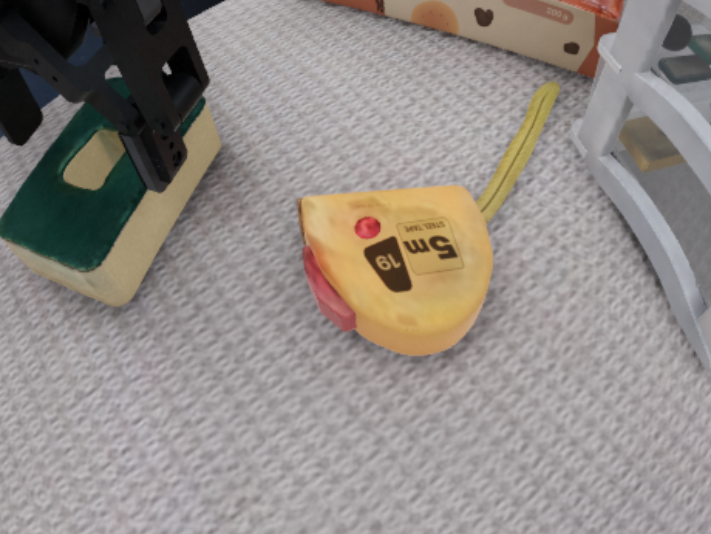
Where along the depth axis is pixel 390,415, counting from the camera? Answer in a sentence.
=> From where the picture was taken, pixel 390,415 is about 0.214 metres away.
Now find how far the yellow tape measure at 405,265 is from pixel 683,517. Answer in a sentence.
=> The actual distance between pixel 683,517 and the yellow tape measure at 405,265 is close to 0.160 metres.
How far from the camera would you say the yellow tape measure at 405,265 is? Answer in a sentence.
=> The camera is separated from the yellow tape measure at 405,265 by 0.210 metres.
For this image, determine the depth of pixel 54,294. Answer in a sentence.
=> The camera's distance to pixel 54,294 comes out to 0.243 metres.
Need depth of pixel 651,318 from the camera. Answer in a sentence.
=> From the lens, pixel 651,318 is about 0.228 metres away.
